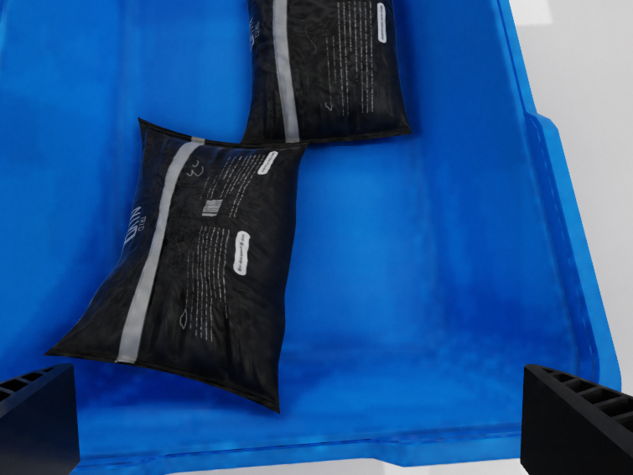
### how far away is pixel (31,258) from the black packet at (218,210)
(Unit: cm) Round it. Format: JSON
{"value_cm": 8}

### farther from camera: pixel (202,307) or pixel (305,124)? Format: JSON
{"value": "pixel (305,124)"}

### What is the Euclidean distance between pixel (202,307) and pixel (305,124), in cm? Round it. Format: JSON
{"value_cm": 12}

### Given 44 cm, is the black packet at (218,210) nearer the camera than that? Format: JSON
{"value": true}

### distance pixel (441,281) and pixel (101,151)
(Unit: cm) Round it. Format: JSON
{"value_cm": 19}

### Looking at this photo, would you say pixel (352,158) is nearer to the camera than pixel (243,444)? Format: JSON
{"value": false}

### What is the depth value of pixel (31,258), in cm? Round it. Format: JSON
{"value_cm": 19}

### Along the viewing direction, how far away is pixel (101,151), in cm? Round it. Format: JSON
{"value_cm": 24}

